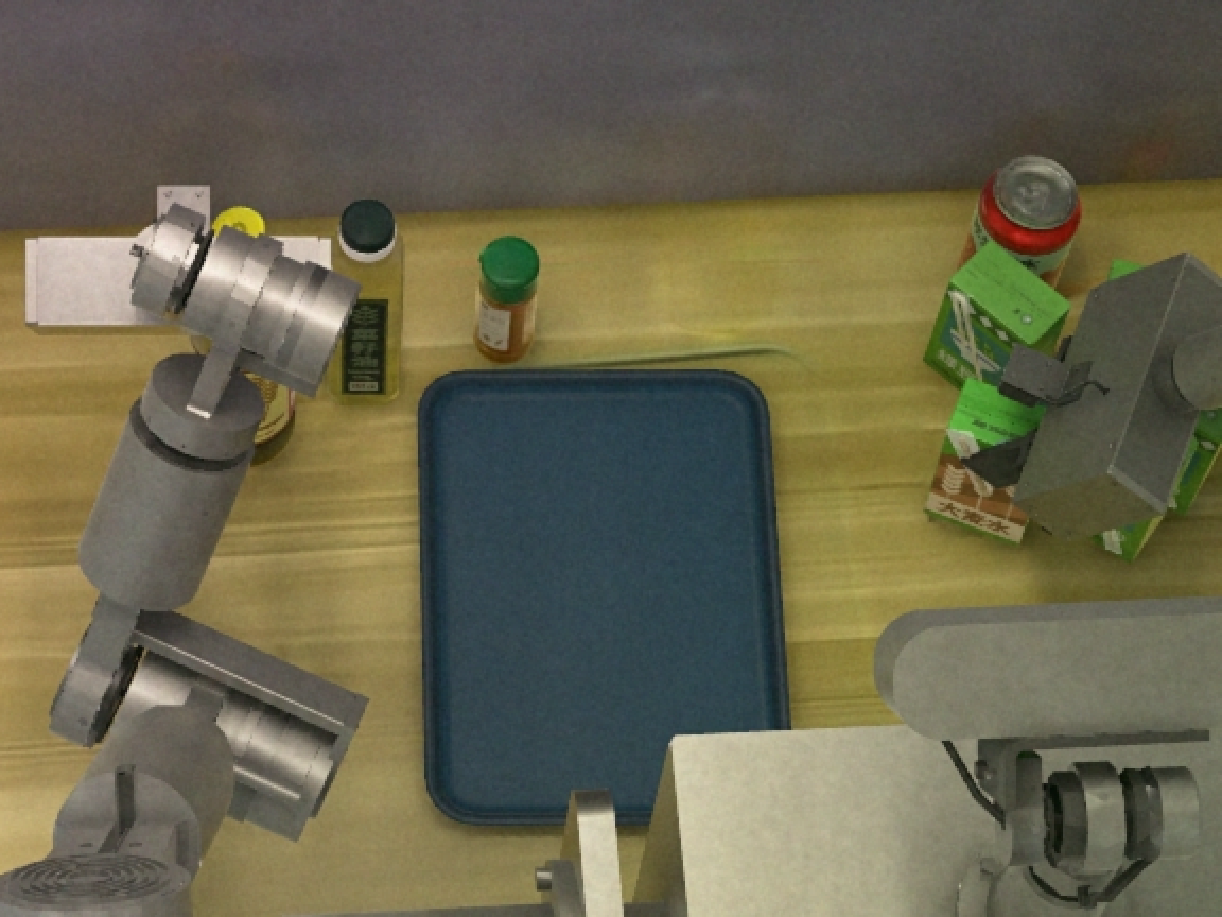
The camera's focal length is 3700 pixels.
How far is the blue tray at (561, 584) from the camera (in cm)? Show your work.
Physical span ~ 21.7 cm
Edges: (420, 600), (782, 592)
Span in the image = sqrt((782 - 420)**2 + (600 - 592)**2) = 362 px
Depth = focal length * physical span / span in the image = 3700 * 21.7 / 362 = 221.8 cm
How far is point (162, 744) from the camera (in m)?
1.672
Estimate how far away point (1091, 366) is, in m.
2.089
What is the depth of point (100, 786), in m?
1.622
